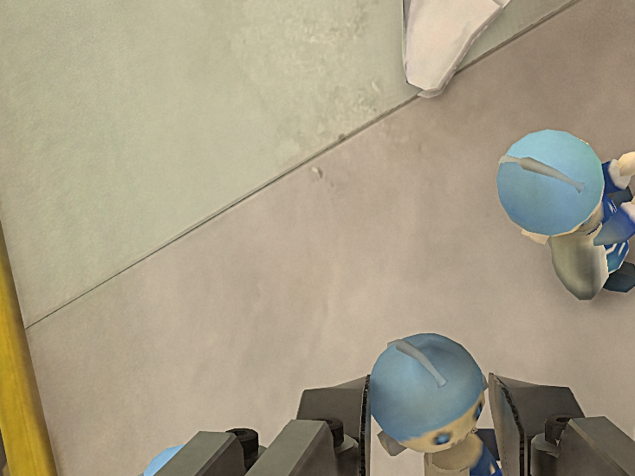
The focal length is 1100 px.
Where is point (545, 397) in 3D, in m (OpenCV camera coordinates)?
(0.040, 0.028, 0.193)

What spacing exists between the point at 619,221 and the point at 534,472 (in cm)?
10.5

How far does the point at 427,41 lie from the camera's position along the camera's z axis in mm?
327

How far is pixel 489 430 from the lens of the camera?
0.24 meters

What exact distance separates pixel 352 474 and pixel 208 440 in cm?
2.6

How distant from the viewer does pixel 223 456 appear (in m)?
0.15

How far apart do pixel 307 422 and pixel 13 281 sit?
0.797 ft

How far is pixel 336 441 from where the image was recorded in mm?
168

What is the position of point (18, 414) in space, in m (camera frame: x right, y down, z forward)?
(-0.093, 0.055, 0.350)

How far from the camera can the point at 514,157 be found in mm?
242

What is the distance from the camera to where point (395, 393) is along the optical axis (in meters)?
0.22

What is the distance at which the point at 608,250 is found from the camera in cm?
26.6

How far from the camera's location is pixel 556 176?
23.6 centimetres

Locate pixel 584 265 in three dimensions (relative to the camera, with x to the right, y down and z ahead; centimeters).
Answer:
(6.5, 0.7, 26.6)

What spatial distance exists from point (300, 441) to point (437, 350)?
75mm

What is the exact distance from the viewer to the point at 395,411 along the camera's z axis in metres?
0.22
